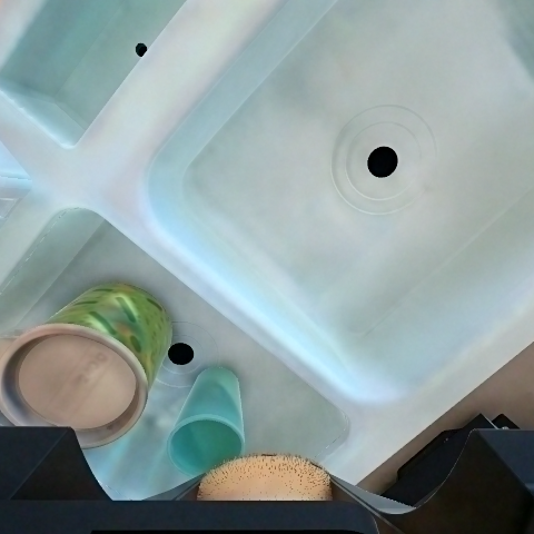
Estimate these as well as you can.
[request] Ignoring left-right and up-down, how far ahead of the fingers along the tool axis is the green patterned can near column 116, row 312?
[reply] About 0.044 m.
[request] What's the vertical misalignment between the gripper heading and the green patterned can near column 116, row 312, seen in the wrist cam?
[reply] Up: 0.059 m.
[request] For the green patterned can near column 116, row 312, what's the left/right correction for the gripper?
[reply] Left: 0.073 m.
